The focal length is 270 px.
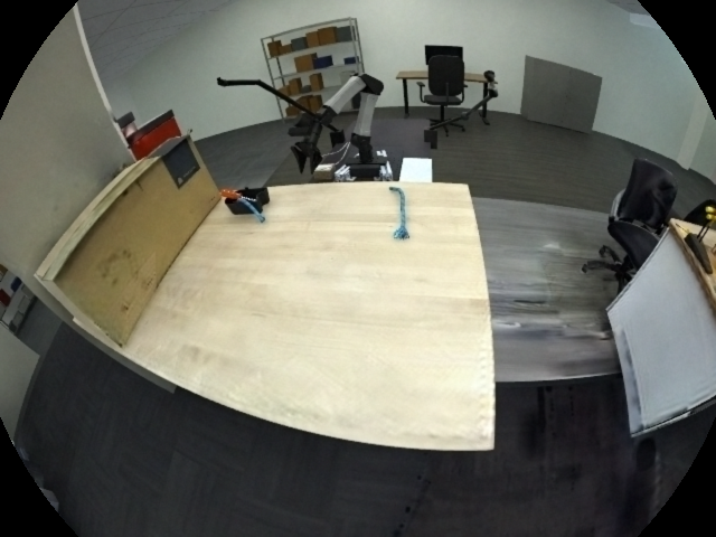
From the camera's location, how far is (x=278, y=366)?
0.523 meters

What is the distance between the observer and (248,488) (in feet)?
3.110

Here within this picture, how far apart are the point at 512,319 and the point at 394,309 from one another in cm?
118.5

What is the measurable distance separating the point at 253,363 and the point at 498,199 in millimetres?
2342

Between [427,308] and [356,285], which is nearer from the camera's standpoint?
[427,308]

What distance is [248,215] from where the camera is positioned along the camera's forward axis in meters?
0.918

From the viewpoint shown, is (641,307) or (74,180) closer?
(74,180)

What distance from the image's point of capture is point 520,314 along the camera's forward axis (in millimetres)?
1394

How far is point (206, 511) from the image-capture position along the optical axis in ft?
2.728

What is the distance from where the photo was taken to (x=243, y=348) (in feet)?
1.839

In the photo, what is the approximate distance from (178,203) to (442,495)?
164.2 cm

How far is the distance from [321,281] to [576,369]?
1509 millimetres

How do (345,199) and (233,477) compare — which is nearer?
(345,199)

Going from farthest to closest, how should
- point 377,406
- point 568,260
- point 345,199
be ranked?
point 568,260 → point 345,199 → point 377,406

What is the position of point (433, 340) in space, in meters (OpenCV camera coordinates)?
(0.154, 0.147, 0.517)

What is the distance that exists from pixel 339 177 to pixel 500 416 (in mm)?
1407

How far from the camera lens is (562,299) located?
139.6 centimetres

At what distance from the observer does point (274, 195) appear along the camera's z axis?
0.983 meters

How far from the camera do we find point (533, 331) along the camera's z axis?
130.7cm

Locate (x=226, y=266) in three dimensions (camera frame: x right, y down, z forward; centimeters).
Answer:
(-40.3, -0.5, 75.1)

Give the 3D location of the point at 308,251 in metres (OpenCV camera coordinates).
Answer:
(-0.140, -0.049, 0.742)

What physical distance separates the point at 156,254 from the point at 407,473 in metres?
1.368

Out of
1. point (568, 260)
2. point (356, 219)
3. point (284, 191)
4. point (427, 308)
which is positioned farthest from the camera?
point (568, 260)
